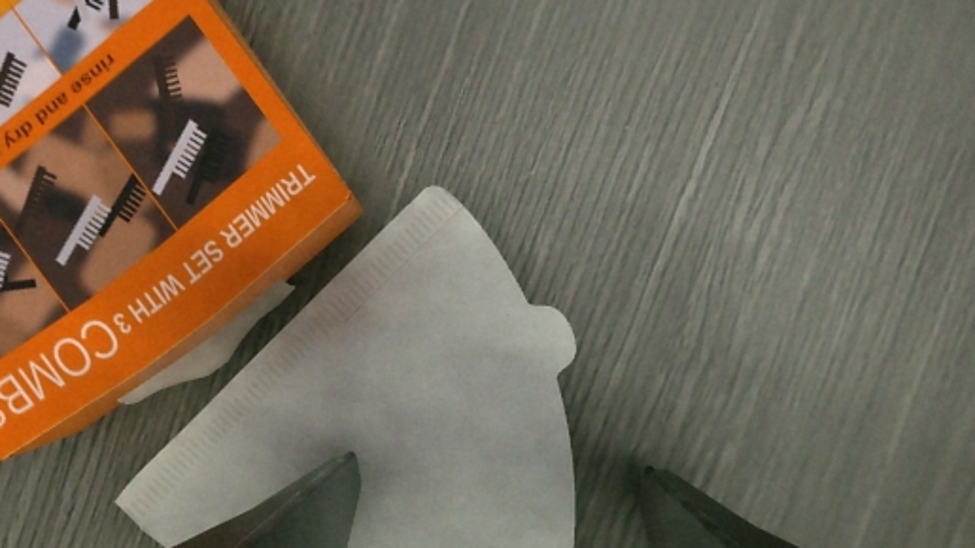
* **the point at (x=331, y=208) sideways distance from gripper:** Left 3.7 centimetres
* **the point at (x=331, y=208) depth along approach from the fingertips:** 2.3 centimetres
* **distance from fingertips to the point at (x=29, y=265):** 11.4 centimetres
